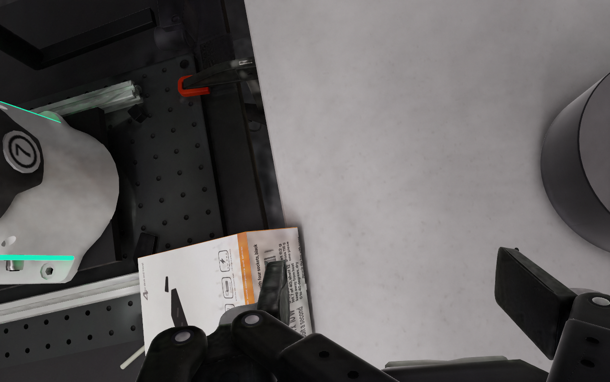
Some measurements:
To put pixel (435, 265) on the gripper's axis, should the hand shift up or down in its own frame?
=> down
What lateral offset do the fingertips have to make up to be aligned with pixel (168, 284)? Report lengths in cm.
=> left: 14.8 centimeters
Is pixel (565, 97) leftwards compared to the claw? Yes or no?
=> no
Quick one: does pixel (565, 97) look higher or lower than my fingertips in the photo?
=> higher
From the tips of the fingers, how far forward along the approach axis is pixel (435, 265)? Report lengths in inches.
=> roughly 3.4 inches
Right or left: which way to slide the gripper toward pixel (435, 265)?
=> right
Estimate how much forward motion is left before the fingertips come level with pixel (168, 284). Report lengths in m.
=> roughly 0.148 meters
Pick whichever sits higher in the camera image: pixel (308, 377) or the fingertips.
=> the fingertips
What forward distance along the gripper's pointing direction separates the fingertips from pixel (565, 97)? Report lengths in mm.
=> roughly 119 millimeters
